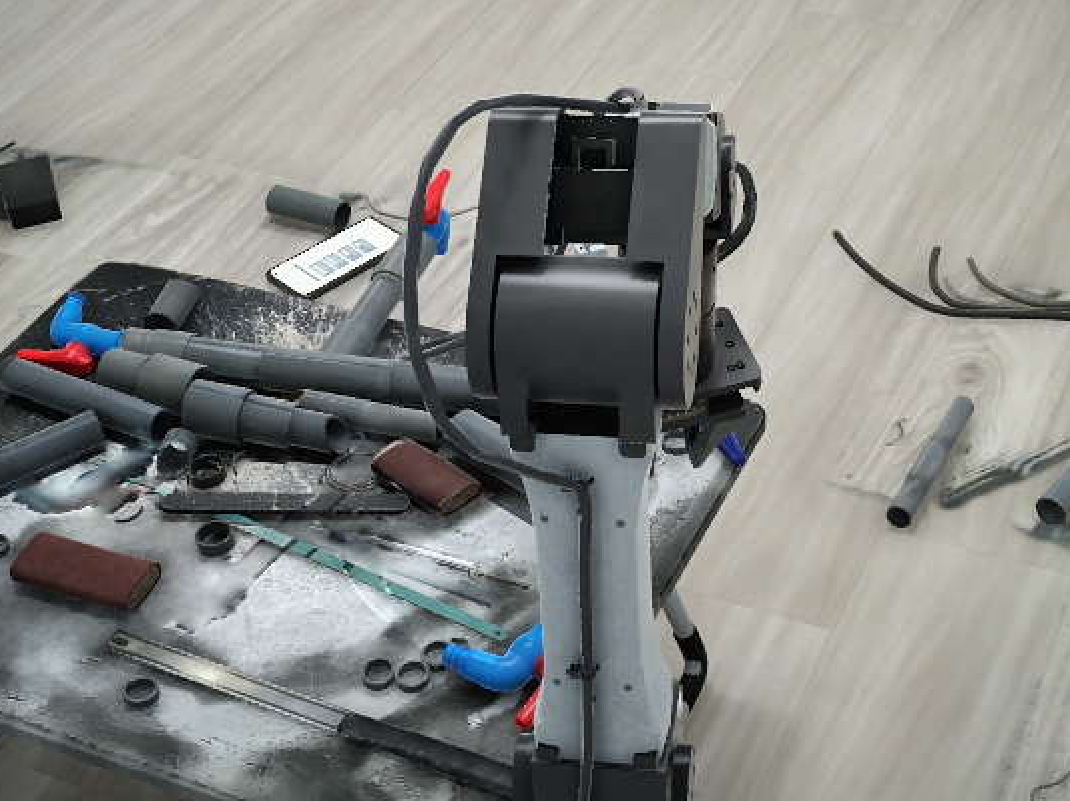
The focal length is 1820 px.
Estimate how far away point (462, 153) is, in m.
2.142
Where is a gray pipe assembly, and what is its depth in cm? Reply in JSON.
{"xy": [219, 404], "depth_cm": 131.8}
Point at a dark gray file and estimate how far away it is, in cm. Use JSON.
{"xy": [259, 506], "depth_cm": 127.6}
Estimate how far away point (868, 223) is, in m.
1.974
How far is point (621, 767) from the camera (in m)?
0.869
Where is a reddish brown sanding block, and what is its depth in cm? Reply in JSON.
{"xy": [55, 569], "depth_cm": 122.4}
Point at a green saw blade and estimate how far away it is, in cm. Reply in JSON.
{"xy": [286, 545], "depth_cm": 125.0}
